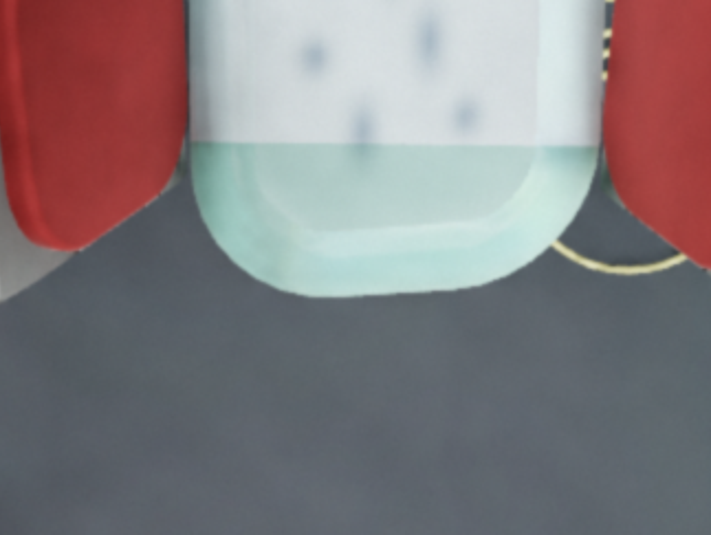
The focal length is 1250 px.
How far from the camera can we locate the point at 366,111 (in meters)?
0.130

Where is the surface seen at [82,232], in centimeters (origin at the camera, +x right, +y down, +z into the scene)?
(-2.5, -0.3, 11.7)

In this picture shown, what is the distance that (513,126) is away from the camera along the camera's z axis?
5.09 inches

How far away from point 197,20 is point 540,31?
36 millimetres

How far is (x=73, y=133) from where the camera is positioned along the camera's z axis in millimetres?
113

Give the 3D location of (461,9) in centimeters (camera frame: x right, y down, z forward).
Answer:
(1.1, -2.6, 12.8)

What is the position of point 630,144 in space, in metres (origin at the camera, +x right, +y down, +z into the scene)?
(0.028, -0.013, 0.127)

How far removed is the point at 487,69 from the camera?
12.9cm

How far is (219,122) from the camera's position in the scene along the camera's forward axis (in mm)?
131

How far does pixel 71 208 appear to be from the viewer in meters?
0.114

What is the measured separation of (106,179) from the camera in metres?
0.119

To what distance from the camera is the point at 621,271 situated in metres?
0.232

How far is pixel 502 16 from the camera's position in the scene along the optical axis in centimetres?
12.8

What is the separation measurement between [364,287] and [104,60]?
0.122ft

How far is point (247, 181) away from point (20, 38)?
0.034 meters
